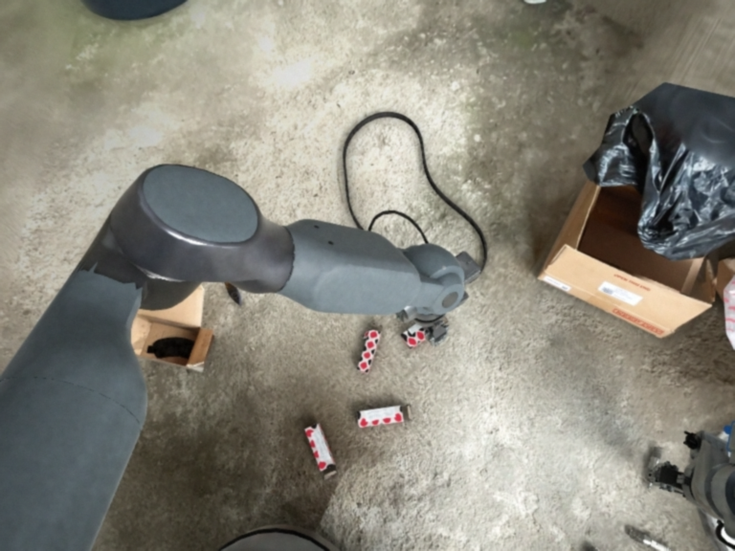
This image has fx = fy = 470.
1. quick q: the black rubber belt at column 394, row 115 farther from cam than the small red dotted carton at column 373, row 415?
yep
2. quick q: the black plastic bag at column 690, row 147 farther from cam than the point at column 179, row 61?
nope
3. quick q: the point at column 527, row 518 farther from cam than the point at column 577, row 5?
nope
